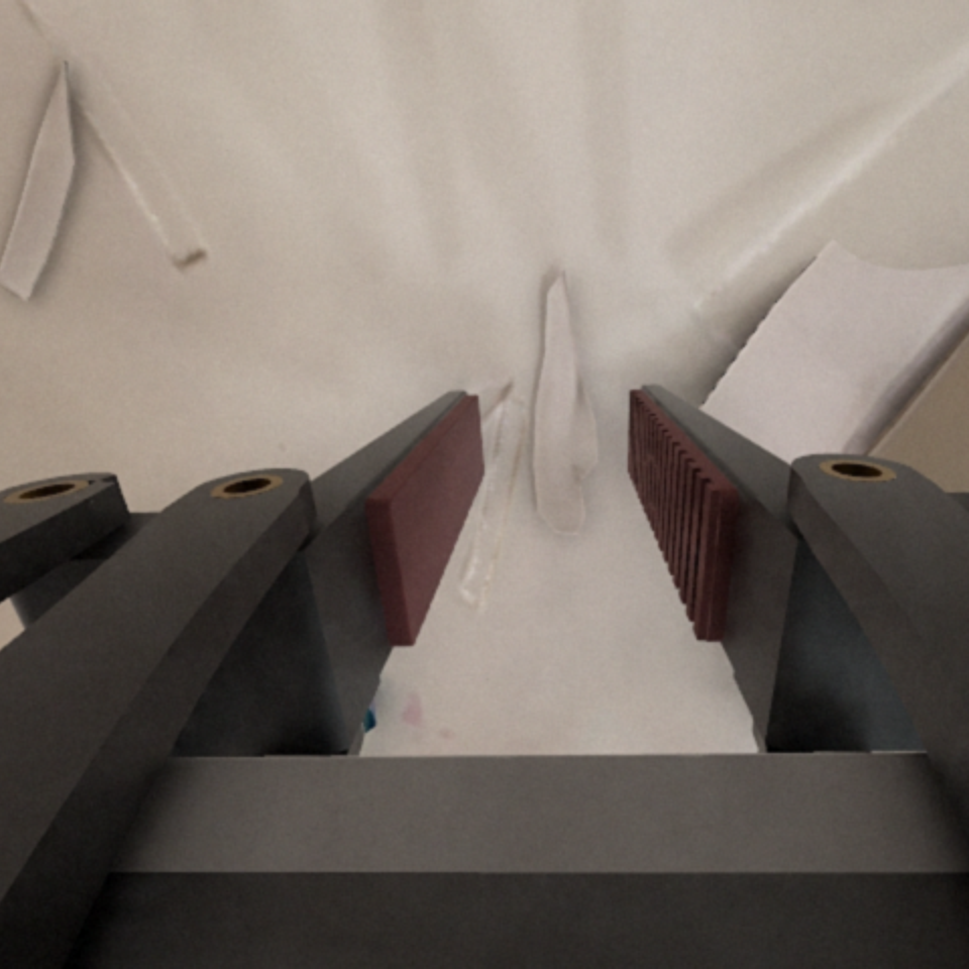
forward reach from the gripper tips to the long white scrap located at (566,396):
0.03 m
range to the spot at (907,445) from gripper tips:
0.10 m
